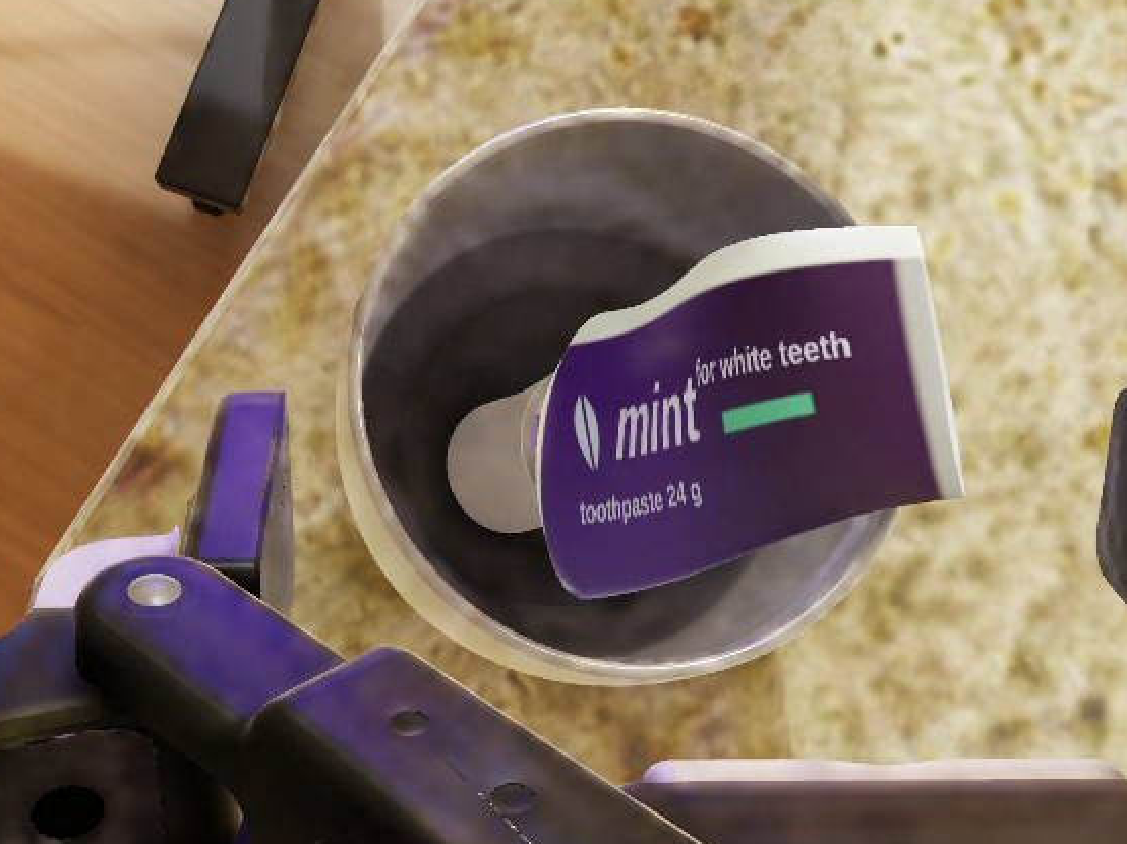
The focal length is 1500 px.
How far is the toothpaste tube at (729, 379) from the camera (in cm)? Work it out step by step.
Actual size ≈ 4.5 cm
Edges: (696, 264), (776, 542)
Apparent size = √((776 − 696)² + (542 − 264)²) = 289 px
Depth = focal length × actual size ÷ apparent size = 1500 × 4.5 ÷ 289 = 23.4 cm
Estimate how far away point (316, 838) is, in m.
0.088
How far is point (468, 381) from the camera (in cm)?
30.9
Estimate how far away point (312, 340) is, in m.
0.316
